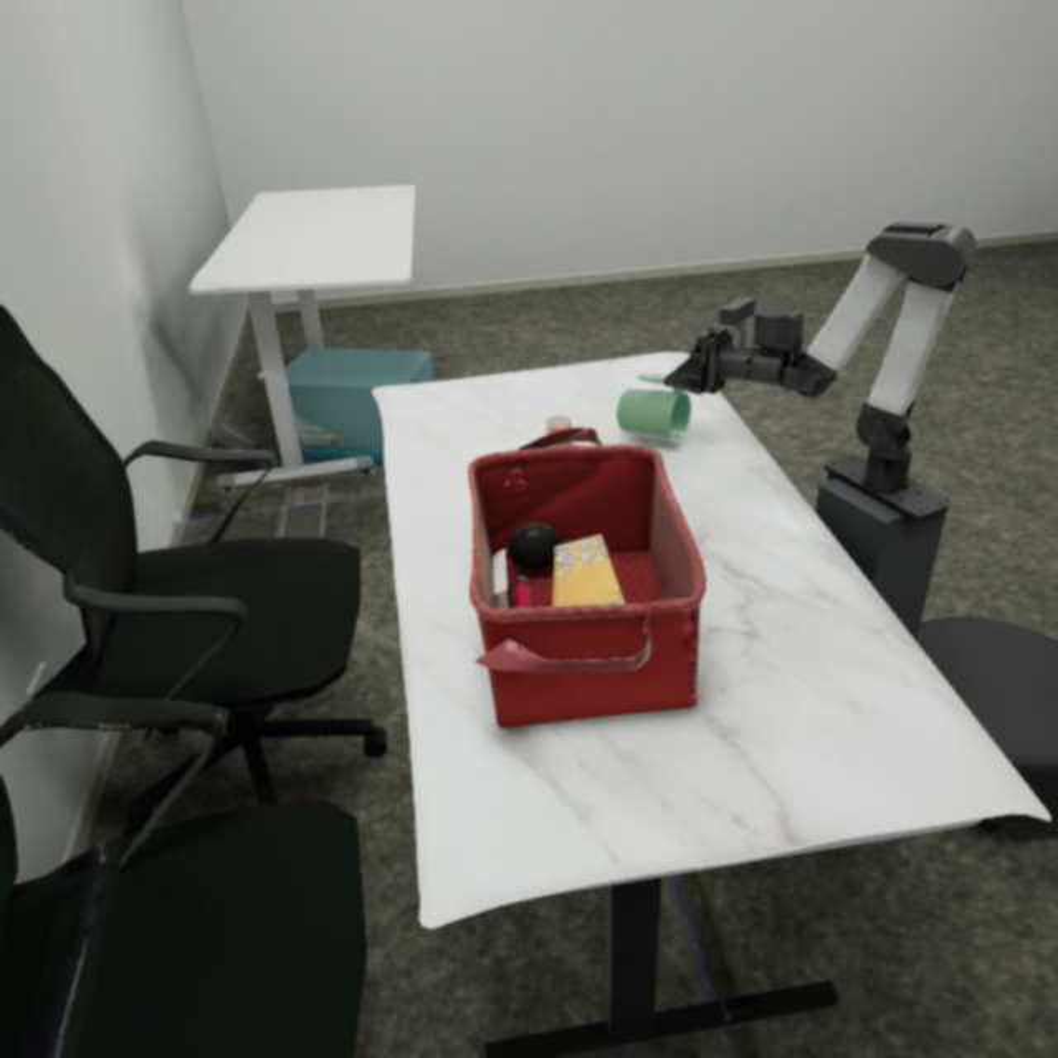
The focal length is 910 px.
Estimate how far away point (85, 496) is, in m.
1.607
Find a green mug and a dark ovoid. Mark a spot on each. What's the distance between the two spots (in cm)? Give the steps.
Green mug: at (660, 410), depth: about 156.4 cm
Dark ovoid: at (541, 538), depth: about 125.8 cm
Offset across the image: about 30.1 cm
Depth offset = 156.4 - 125.8 = 30.6 cm
Distance = sqrt(offset across the image^2 + depth offset^2) = sqrt(30.1^2 + 30.6^2) = 42.9 cm
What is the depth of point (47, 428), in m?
1.598
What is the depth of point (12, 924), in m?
1.190
